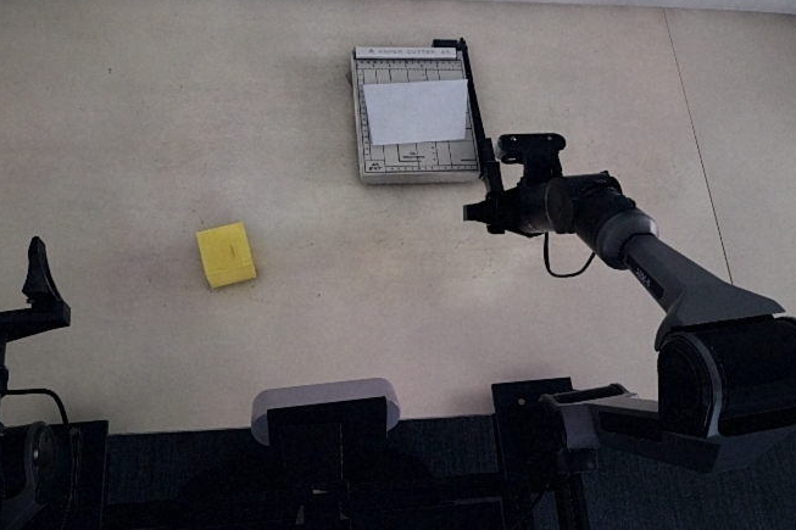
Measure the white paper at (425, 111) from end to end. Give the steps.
Actual size ≈ 15.4 cm
Opposite edges: (368, 115), (466, 109)
Size in the image = sqrt((466 - 368)^2 + (115 - 109)^2) = 98 px
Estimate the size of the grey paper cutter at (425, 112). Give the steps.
Actual size ≈ 18.7 cm
Opposite edges: (356, 121), (473, 106)
Size in the image = sqrt((473 - 356)^2 + (121 - 106)^2) = 118 px
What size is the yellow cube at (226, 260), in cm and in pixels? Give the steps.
Actual size ≈ 7.8 cm
Opposite edges: (219, 228), (232, 282)
Size in the image = sqrt((232 - 219)^2 + (282 - 228)^2) = 56 px
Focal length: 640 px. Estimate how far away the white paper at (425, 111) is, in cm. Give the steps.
Distance from the camera = focal length * actual size / size in the image = 640 * 15.4 / 98 = 100.6 cm
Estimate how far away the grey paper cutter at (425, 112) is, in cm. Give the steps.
Distance from the camera = focal length * actual size / size in the image = 640 * 18.7 / 118 = 101.4 cm
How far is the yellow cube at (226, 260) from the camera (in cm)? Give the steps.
Distance from the camera = focal length * actual size / size in the image = 640 * 7.8 / 56 = 89.1 cm
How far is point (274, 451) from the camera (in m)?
0.38
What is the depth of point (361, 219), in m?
0.94
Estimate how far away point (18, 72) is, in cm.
94.6
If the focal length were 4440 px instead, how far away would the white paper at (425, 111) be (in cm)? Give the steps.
Distance from the camera = focal length * actual size / size in the image = 4440 * 15.4 / 98 = 697.7 cm
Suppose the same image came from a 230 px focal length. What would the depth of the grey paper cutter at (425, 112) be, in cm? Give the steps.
Distance from the camera = focal length * actual size / size in the image = 230 * 18.7 / 118 = 36.4 cm
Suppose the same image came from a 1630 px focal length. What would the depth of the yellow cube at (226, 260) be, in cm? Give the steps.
Distance from the camera = focal length * actual size / size in the image = 1630 * 7.8 / 56 = 227.0 cm
